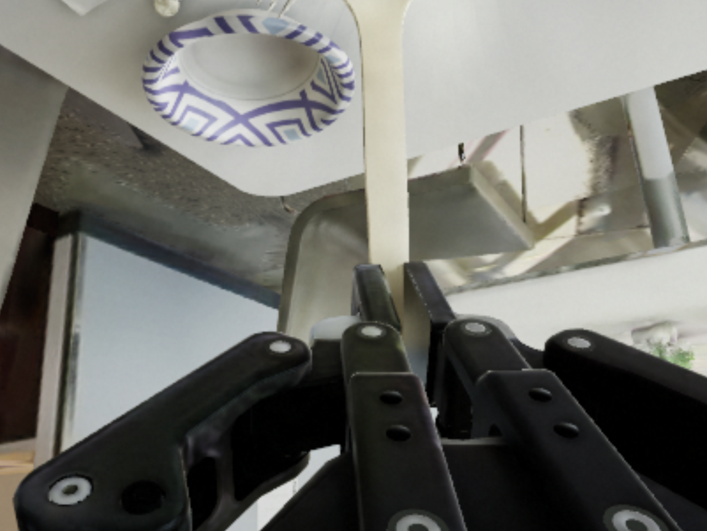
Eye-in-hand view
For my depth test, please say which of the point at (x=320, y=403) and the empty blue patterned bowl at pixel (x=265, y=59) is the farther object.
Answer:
the empty blue patterned bowl at pixel (x=265, y=59)
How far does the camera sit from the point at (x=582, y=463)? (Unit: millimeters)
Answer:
about 87 millimeters
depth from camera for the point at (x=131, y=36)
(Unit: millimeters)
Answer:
about 441 millimeters
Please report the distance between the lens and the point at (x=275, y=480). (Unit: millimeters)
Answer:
about 121 millimeters
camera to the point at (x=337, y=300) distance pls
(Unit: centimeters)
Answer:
about 167.7 centimeters
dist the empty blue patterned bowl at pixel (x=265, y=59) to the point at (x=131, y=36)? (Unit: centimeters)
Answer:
about 9.6 centimeters
